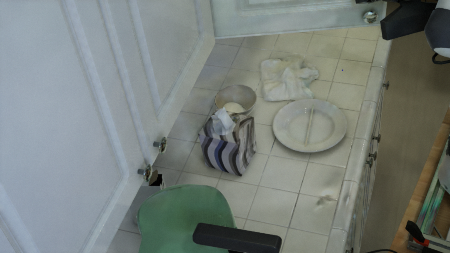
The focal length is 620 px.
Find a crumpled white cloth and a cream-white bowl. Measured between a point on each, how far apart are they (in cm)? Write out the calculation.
Crumpled white cloth: at (292, 82), depth ≈ 192.9 cm
Cream-white bowl: at (228, 93), depth ≈ 188.9 cm
Difference across the image ≈ 20.3 cm
Depth difference = 192.9 - 188.9 = 4.0 cm
Distance = sqrt(difference across the image^2 + depth difference^2) = sqrt(20.3^2 + 4.0^2) = 20.7 cm
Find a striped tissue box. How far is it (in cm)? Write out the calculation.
Position in the image: (230, 148)
Edges: (219, 169), (236, 112)
Size in the image = sqrt((236 - 219)^2 + (169 - 112)^2) = 59 px
True size ≈ 16.7 cm
Distance = focal length * true size / size in the image = 620 * 16.7 / 59 = 175.5 cm
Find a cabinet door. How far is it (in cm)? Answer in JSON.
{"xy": [154, 31], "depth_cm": 103.5}
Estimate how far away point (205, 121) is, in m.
1.874
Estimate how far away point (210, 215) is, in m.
1.358
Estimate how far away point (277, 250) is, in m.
1.180
